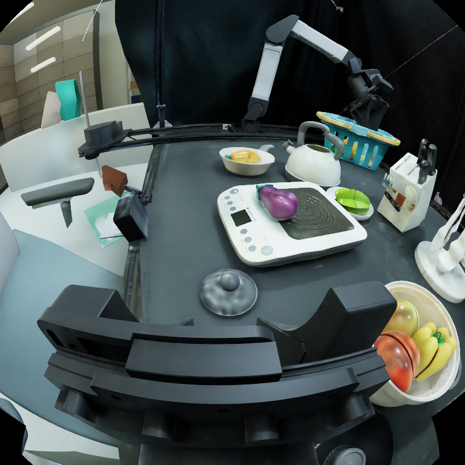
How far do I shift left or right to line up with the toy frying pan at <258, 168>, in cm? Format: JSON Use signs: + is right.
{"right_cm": 6.7}
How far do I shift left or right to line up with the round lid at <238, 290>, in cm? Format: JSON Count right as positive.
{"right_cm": 1.3}
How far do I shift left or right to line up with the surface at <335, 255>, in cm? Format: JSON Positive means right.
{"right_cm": 14.9}
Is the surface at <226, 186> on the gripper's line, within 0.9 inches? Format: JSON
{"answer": false}
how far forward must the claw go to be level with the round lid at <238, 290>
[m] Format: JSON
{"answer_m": 0.047}
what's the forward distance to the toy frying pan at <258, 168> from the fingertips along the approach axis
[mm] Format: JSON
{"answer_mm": 301}
